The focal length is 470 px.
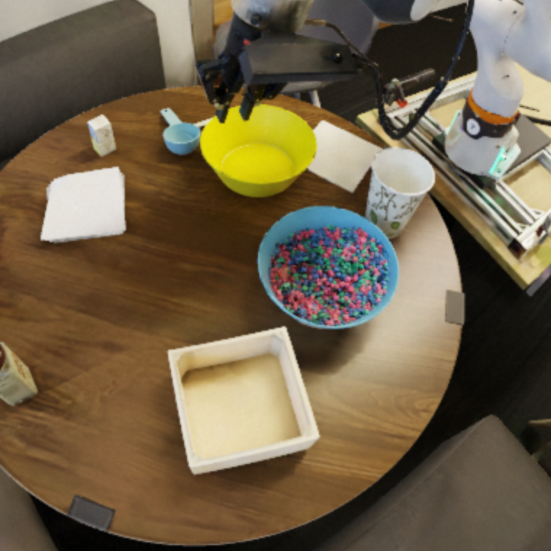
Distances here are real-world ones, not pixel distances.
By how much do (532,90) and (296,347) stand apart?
130.1 cm

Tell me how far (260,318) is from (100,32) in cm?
144.5

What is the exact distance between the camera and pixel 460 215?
1.005 meters

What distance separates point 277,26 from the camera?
44.0 cm

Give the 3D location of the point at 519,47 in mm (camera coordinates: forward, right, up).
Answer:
(715, 471, 399)

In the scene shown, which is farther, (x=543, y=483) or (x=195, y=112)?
(x=543, y=483)

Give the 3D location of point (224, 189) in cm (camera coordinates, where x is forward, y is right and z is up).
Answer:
(70.0, -7.8, 13.2)

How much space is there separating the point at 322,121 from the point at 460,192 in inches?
16.86

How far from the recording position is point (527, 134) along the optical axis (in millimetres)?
1093

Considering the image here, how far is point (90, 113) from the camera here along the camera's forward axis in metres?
0.776

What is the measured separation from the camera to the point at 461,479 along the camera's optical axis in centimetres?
109.0

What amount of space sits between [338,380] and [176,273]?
25.4 cm

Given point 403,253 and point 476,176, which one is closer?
point 403,253

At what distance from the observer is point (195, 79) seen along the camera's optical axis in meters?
2.325

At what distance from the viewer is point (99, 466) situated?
47.4 centimetres

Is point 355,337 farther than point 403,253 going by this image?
No

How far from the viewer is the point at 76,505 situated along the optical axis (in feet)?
1.460
